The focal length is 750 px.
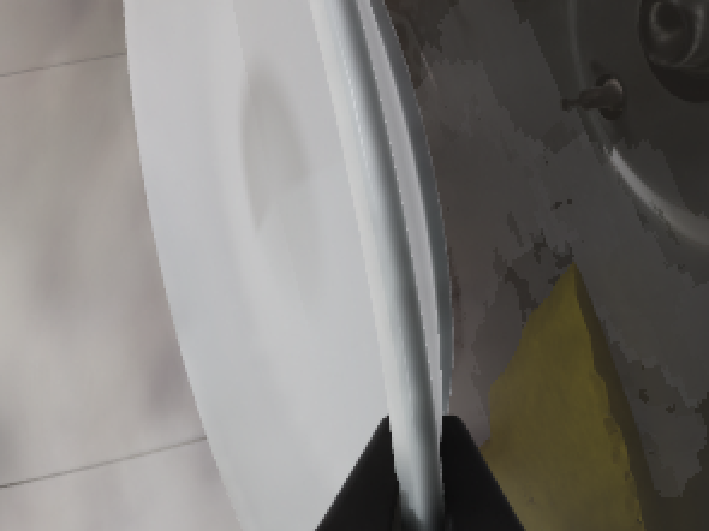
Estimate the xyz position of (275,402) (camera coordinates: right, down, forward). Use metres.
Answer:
(-0.025, 0.044, 0.238)

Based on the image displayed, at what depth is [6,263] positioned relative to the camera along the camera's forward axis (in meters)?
0.55

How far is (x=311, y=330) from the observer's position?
18.5cm

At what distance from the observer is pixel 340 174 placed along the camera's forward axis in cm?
14.0

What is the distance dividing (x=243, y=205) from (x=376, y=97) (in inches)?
6.35

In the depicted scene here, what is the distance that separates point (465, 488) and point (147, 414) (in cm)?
50.6

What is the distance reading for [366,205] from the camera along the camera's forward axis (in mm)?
70

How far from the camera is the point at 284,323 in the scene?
0.21m

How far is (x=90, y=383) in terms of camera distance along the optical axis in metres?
0.55

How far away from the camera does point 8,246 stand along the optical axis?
555 millimetres

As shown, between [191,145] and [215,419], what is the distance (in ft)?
0.32

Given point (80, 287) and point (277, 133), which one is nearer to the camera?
point (277, 133)

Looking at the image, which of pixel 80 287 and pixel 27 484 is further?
pixel 80 287

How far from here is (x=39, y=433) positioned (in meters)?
0.53

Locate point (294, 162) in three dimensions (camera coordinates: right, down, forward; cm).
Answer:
(-1.3, -2.3, 16.6)

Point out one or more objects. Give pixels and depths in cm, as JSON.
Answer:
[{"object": "white plate", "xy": [344, 301], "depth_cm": 15.5}]
